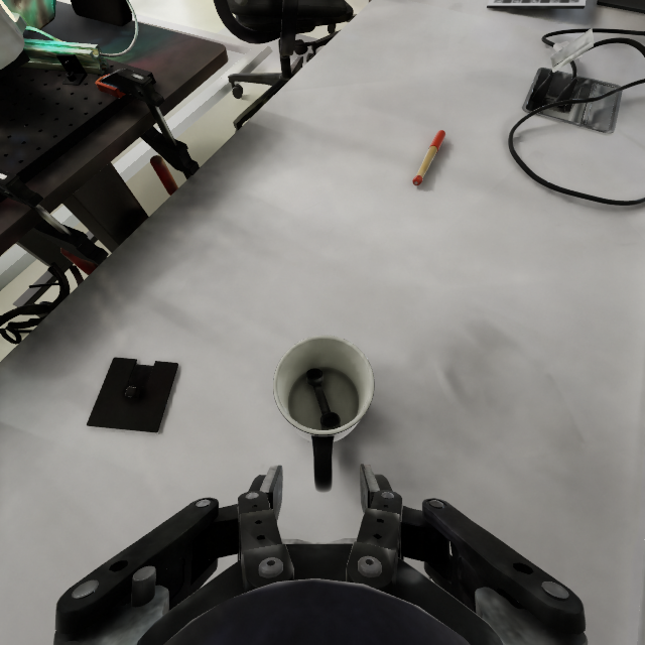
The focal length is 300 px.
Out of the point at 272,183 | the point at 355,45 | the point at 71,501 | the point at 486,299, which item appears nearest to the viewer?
the point at 71,501

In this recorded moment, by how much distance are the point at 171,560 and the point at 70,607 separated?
2.9 centimetres

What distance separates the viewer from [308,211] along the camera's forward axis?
0.457 m

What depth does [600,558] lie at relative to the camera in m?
0.276

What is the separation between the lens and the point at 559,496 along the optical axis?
0.975 ft

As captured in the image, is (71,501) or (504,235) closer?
(71,501)

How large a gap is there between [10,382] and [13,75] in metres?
0.438

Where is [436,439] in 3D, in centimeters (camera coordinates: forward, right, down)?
(31.9, 12.0, 12.4)

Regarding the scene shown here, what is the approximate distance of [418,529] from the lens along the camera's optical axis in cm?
12.1

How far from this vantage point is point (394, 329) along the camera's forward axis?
374 mm

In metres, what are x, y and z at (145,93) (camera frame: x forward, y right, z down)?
(0.377, -0.220, -0.285)

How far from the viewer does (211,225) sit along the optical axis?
0.445 metres

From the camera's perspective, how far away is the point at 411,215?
0.454m

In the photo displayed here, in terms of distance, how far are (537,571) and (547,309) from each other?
1.257 ft

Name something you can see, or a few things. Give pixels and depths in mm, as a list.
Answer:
- black square plate [143,407]: 330 mm
- black mug [297,406]: 326 mm

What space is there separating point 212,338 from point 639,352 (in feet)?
1.679

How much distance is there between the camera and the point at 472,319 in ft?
1.244

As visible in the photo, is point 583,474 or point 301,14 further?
point 301,14
